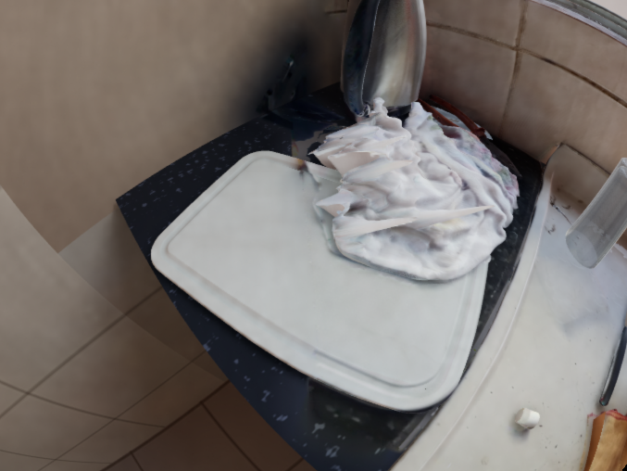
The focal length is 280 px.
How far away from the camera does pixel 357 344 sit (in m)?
0.20

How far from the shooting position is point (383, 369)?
0.19 meters

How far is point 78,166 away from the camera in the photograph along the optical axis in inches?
10.29

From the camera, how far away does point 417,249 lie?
0.25 meters

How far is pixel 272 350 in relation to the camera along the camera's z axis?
0.658 feet

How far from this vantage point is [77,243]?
0.31 metres

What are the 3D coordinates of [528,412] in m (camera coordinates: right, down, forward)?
(0.177, 0.145, 0.151)

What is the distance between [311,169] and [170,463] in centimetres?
117.1

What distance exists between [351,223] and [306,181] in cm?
9.3

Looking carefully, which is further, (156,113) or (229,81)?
(229,81)

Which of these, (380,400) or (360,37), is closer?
(380,400)

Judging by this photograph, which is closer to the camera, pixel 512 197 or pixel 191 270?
pixel 191 270

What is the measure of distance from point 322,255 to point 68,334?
0.49 metres

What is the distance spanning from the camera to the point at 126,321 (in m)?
0.46

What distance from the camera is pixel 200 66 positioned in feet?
1.04

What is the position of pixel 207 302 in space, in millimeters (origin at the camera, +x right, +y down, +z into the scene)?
(-90, 59, 227)

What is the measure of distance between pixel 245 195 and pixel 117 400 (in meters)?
0.72
